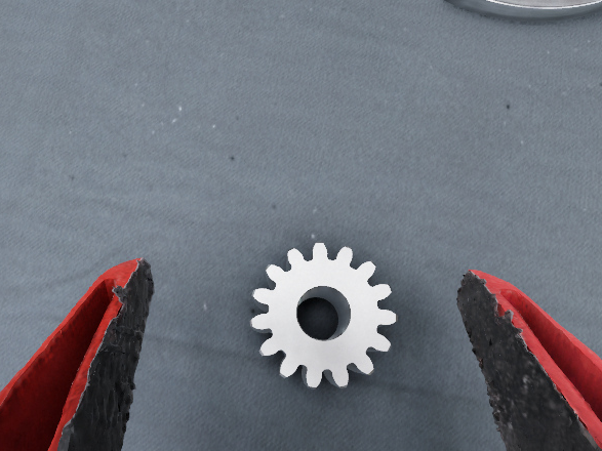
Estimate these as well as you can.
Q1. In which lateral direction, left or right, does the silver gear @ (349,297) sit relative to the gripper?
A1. Right

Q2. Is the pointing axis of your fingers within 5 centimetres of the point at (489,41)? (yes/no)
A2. No

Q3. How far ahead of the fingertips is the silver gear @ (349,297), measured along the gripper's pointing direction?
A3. 2.1 centimetres

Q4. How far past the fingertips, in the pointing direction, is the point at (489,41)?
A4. 11.3 centimetres

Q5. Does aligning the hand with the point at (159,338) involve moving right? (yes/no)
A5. No

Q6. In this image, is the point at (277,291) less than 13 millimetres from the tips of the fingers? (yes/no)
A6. No

